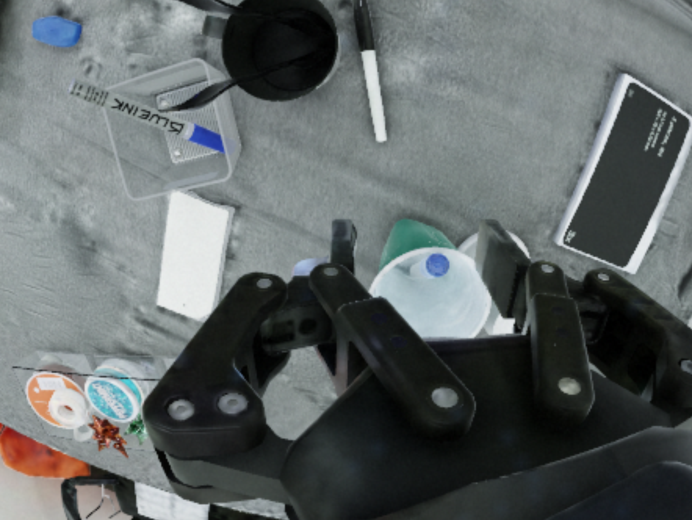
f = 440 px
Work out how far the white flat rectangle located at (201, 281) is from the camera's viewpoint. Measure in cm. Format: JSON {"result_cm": 45.5}
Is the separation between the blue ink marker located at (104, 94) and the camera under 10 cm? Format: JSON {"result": false}
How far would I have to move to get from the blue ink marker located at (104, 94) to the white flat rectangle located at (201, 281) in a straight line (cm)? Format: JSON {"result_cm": 22.3}
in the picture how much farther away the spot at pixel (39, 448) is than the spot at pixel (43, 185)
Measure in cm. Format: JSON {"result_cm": 92.2}
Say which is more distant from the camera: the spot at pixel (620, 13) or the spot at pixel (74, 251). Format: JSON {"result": "spot at pixel (74, 251)"}
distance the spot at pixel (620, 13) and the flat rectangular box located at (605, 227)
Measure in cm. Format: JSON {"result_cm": 22.8}
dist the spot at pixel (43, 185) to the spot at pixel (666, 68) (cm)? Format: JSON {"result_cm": 71.5}
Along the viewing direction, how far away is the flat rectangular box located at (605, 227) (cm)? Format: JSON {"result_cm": 41.5}
